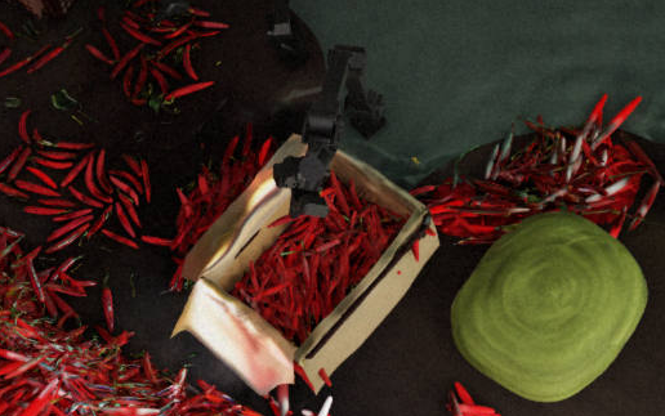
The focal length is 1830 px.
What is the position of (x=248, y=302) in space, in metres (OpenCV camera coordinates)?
(-0.189, 0.211, 4.095)

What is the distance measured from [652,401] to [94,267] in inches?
52.91

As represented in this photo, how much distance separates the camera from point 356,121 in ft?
14.415

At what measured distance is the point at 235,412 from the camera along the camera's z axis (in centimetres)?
407.2

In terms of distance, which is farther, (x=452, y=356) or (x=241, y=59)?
(x=241, y=59)

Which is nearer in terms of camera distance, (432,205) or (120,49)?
(432,205)

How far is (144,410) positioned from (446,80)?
1.179 metres

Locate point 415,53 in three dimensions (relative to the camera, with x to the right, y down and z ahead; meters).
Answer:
(0.207, -0.385, 4.547)

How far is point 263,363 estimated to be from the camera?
3.975 metres

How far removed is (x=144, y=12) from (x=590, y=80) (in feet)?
3.778

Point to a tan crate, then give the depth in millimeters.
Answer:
(258,338), 3967 millimeters

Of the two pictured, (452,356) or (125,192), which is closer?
(452,356)

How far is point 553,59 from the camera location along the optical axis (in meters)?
4.489

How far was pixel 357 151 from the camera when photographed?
174.34 inches

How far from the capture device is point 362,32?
15.066 ft

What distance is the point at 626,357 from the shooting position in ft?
13.430

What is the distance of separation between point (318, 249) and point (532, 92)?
0.709 m

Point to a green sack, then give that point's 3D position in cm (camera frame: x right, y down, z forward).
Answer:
[548, 325], at (47.2, 25.6, 399.3)

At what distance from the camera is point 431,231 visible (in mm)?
4092
